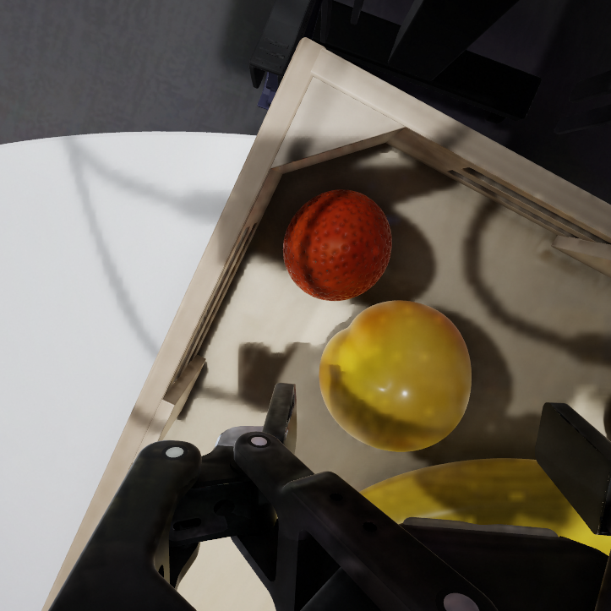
the small red fruit near (326, 257) camera distance	16 cm
camera-nearest of pixel (293, 376) and pixel (358, 235)	pixel (358, 235)
the small red fruit near (326, 257) distance from pixel (293, 376)	8 cm
closer: pixel (351, 575) or pixel (220, 15)	pixel (351, 575)
pixel (368, 82) depth value	14 cm
sensor-to-pixel (488, 595) distance	7 cm
viewer distance to pixel (118, 576)	7 cm
